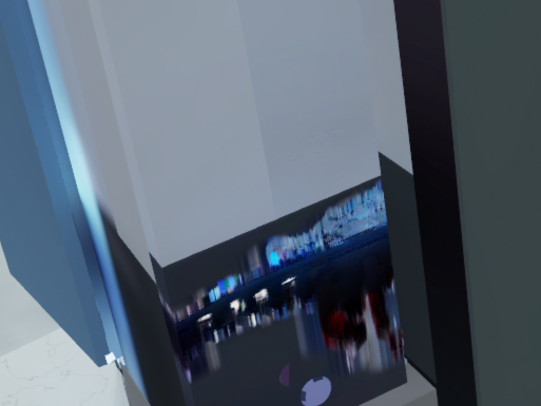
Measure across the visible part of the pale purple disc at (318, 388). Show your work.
True span ≈ 6.8 cm
Opposite edges: (303, 404), (328, 379)
Span in pixels = sqrt((328 - 303)^2 + (404 - 379)^2) = 35 px
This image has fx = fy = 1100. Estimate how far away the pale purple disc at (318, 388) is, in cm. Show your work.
Distance = focal length * true span / span in pixels = 1100 * 6.8 / 35 = 213.7 cm
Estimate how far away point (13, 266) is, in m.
2.787
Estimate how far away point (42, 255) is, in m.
2.486
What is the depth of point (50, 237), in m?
2.371
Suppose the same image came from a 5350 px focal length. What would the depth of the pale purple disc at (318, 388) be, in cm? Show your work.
Distance = focal length * true span / span in pixels = 5350 * 6.8 / 35 = 1039.4 cm
